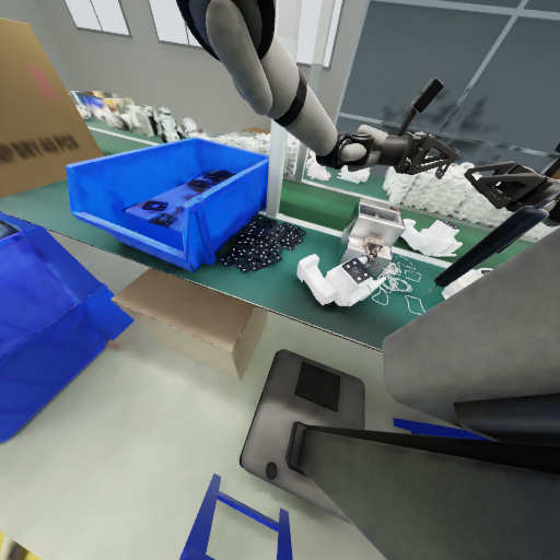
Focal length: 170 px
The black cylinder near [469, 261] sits 14.3 in from the camera.
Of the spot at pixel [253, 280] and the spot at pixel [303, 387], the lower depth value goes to the spot at pixel [253, 280].
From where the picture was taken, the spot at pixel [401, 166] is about 14.4 in away.
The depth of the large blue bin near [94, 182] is 16.3 in.
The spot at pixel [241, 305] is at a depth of 26.1 in.
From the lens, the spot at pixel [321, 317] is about 16.3 in away.
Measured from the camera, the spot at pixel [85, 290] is 30.9 in away.
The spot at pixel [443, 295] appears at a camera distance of 19.6 in.
